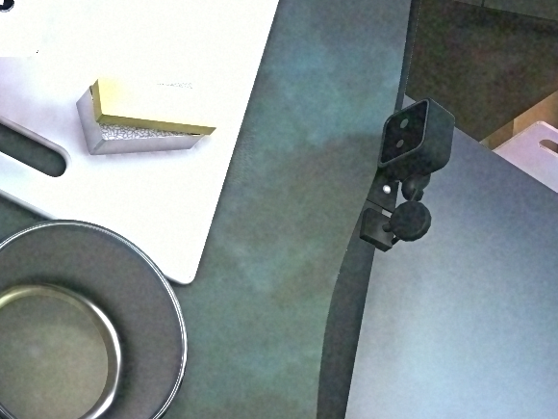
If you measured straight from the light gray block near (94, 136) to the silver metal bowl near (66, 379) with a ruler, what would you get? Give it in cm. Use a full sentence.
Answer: The light gray block near (94, 136) and the silver metal bowl near (66, 379) sit about 14.3 cm from each other.
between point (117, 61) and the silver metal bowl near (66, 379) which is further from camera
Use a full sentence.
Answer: Comparing point (117, 61) with the silver metal bowl near (66, 379), the object at greater depth is point (117, 61).
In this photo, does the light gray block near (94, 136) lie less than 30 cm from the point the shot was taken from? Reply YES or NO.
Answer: NO
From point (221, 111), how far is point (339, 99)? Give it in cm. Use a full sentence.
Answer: The estimated distance from point (339, 99) to point (221, 111) is 10.4 cm.
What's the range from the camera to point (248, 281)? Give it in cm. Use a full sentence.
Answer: The distance from the camera to point (248, 281) is 70.0 cm.
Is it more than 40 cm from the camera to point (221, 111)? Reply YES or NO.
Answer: YES
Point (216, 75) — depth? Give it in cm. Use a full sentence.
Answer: The range from the camera to point (216, 75) is 74.2 cm.
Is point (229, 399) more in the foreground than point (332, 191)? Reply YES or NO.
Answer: YES
